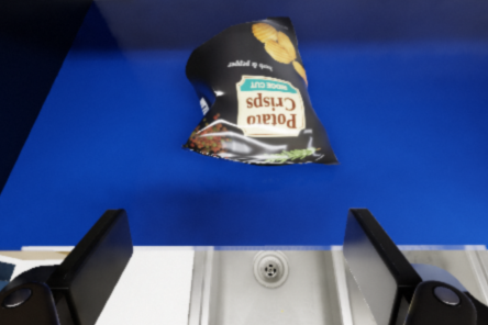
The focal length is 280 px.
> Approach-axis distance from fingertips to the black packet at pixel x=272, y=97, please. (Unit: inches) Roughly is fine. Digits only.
4
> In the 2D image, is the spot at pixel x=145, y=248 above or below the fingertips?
below
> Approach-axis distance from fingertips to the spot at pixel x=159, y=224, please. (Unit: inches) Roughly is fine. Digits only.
3
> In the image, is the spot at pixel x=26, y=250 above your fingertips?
no
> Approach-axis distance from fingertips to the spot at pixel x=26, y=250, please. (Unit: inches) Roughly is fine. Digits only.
3
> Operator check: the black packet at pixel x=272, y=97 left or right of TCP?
right
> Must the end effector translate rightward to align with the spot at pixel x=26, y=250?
no
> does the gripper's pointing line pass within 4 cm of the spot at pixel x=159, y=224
no
